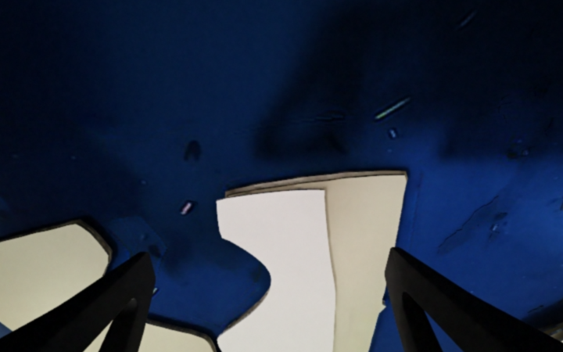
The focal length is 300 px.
Query: How far off is the surface at (482, 292) from whoever took this picture?
(A) 190 mm
(B) 131 mm
Result: (A) 190 mm
Query: How far off is the surface at (52, 331) from whoever took this picture?
(A) 29 mm
(B) 14 mm
(C) 133 mm
(D) 62 mm
Result: (D) 62 mm
Query: How far off is the surface at (249, 204) from whoever took this picture?
(A) 315 mm
(B) 150 mm
Result: (B) 150 mm
Query: How far off is the surface at (288, 141) from whoever took this picture?
(A) 77 mm
(B) 143 mm
Result: (B) 143 mm
Query: How far off is the surface at (245, 308) from whoever took this picture?
(A) 193 mm
(B) 615 mm
(C) 344 mm
(D) 1097 mm
Result: (A) 193 mm
Query: How far off is the surface at (331, 174) from whoever took this picture?
(A) 148 mm
(B) 227 mm
(C) 528 mm
(D) 346 mm
Result: (A) 148 mm
Query: How far apart, point to point, are the surface at (331, 174) and the surface at (245, 308)?
(A) 187 mm
(B) 107 mm
Result: (B) 107 mm
